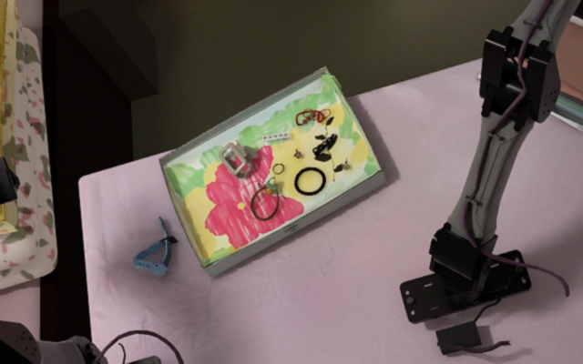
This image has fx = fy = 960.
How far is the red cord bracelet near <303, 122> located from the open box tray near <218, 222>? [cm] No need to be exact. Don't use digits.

twenty-four centimetres

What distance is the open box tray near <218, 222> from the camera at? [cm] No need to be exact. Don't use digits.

one hundred seventy-four centimetres

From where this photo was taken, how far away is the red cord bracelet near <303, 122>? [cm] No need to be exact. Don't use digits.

one hundred seventy-seven centimetres

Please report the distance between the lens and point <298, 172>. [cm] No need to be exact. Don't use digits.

one hundred seventy-three centimetres

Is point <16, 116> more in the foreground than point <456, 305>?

no

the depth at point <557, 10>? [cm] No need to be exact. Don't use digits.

one hundred twenty-five centimetres

